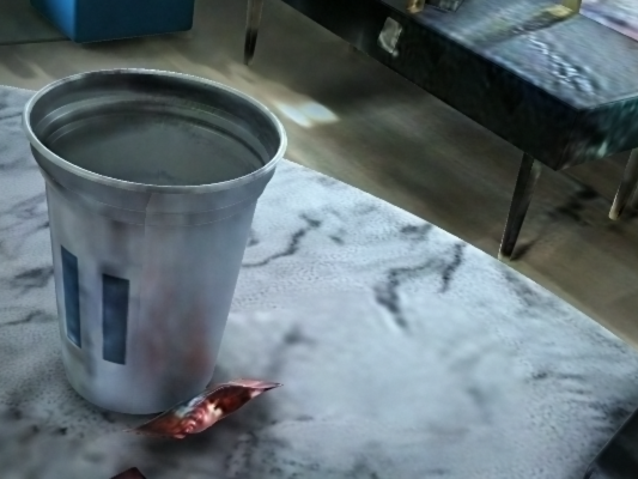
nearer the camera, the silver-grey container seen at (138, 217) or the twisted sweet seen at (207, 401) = silver-grey container
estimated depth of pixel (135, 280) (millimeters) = 312
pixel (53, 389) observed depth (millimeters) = 365
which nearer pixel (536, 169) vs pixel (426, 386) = pixel (426, 386)
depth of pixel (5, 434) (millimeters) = 341
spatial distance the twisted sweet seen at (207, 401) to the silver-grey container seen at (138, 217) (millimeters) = 93
